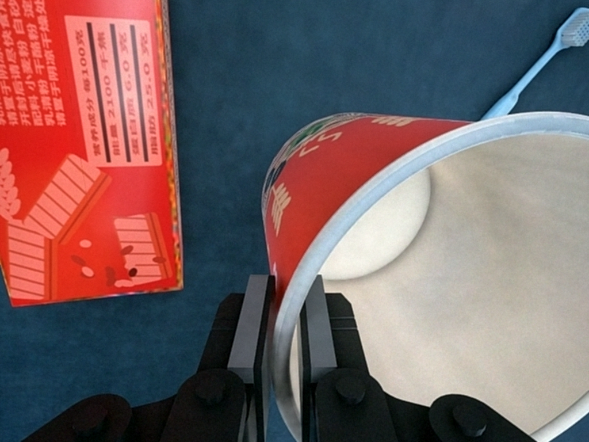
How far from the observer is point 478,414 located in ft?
0.211

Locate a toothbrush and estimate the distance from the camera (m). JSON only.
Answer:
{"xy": [575, 26], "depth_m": 0.260}

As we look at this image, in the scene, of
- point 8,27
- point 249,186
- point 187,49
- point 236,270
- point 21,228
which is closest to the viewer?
point 8,27

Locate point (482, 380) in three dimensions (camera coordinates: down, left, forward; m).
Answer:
(0.058, -0.069, 0.147)

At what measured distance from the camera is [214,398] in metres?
0.067

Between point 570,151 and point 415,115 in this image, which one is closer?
point 570,151

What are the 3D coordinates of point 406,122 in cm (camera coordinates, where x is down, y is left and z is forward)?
(-3.0, -3.4, 12.0)

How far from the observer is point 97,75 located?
175mm

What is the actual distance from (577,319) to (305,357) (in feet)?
0.355

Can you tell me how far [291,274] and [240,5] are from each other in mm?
185

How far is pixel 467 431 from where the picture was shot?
62 mm

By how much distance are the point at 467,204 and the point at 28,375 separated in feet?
1.008

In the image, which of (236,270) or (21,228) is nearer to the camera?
(21,228)

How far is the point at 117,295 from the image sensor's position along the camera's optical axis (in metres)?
0.217

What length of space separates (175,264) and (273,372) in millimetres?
141

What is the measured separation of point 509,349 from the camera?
0.488ft

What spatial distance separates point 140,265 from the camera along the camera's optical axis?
214 millimetres

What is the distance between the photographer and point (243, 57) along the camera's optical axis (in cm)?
23.3
